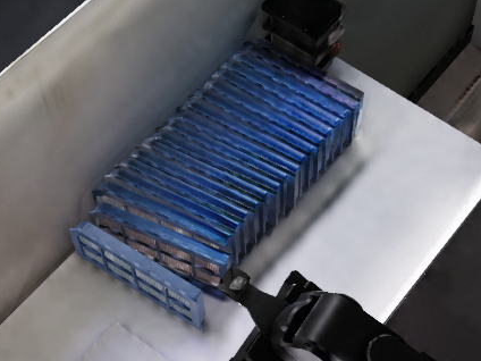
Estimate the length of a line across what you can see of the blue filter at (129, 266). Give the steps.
Actual size ~ 20.9 cm
Edges: (69, 229), (205, 313)
Size in pixels = sqrt((205 - 69)**2 + (313 - 229)**2) = 160 px
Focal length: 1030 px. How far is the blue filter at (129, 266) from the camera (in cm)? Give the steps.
Depth = focal length * actual size / size in pixels = 1030 * 20.9 / 160 = 134.5 cm
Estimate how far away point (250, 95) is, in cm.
145.6
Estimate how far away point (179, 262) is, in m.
1.373
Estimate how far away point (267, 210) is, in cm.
141.5
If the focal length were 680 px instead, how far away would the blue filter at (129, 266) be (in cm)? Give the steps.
Depth = focal length * actual size / size in pixels = 680 * 20.9 / 160 = 88.8 cm
